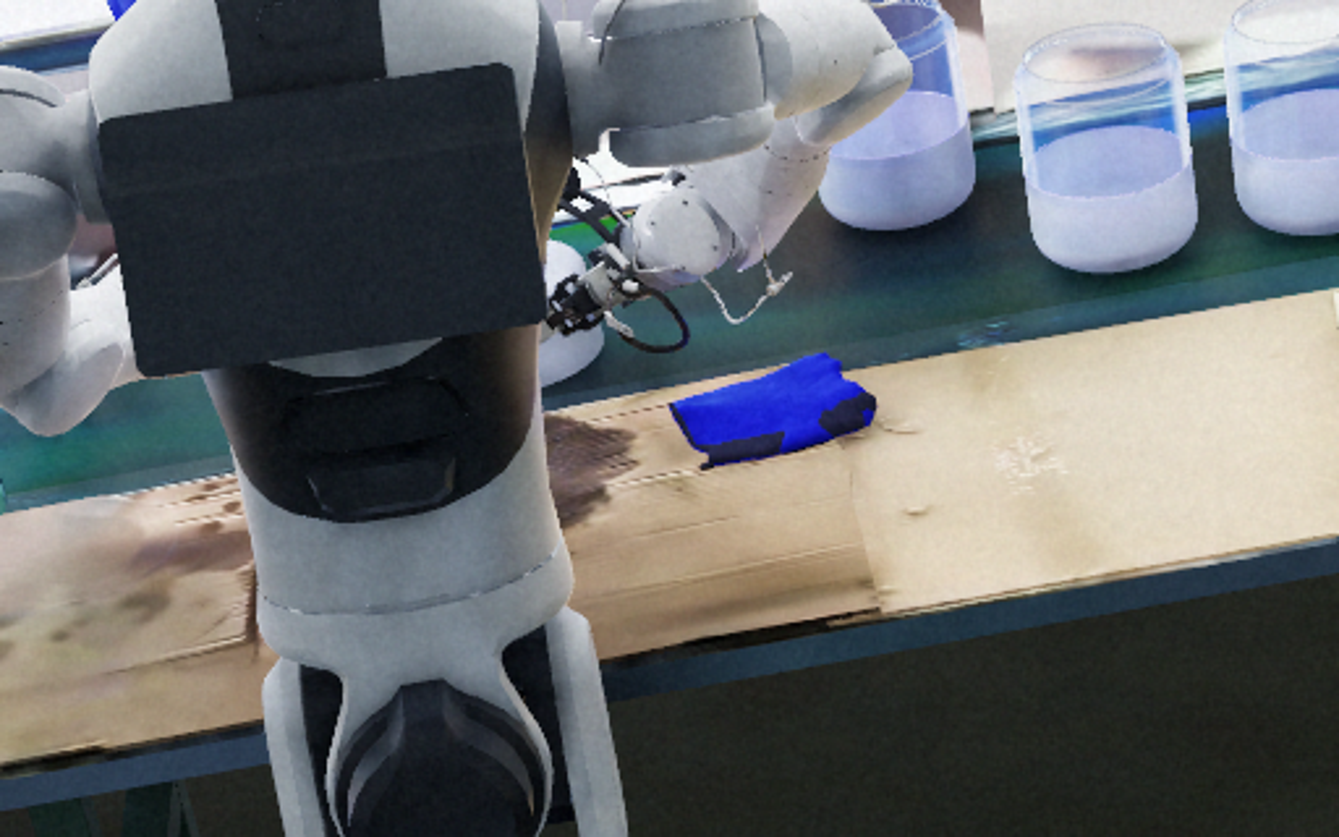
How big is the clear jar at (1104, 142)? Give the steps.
Physical span ≈ 23.1 cm
Edge pixels: (1090, 24), (1121, 271)
Apparent span = √((1121 − 1090)² + (271 − 24)²) = 249 px
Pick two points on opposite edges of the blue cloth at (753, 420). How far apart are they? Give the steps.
Physical span ≈ 15.5 cm
Edge pixels: (688, 443), (860, 385)
Apparent span = √((860 − 688)² + (443 − 385)²) = 182 px
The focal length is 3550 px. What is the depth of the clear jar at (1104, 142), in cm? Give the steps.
Depth = focal length × physical span / apparent span = 3550 × 23.1 / 249 = 329.3 cm
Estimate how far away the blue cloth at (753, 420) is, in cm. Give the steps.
Depth = focal length × physical span / apparent span = 3550 × 15.5 / 182 = 302.3 cm
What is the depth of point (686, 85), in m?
2.420
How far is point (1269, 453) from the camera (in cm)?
288.6
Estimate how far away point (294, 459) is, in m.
2.455
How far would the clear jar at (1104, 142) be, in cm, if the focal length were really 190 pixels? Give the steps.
Depth = focal length × physical span / apparent span = 190 × 23.1 / 249 = 17.6 cm
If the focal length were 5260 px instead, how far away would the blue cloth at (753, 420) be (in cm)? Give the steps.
Depth = focal length × physical span / apparent span = 5260 × 15.5 / 182 = 448.0 cm
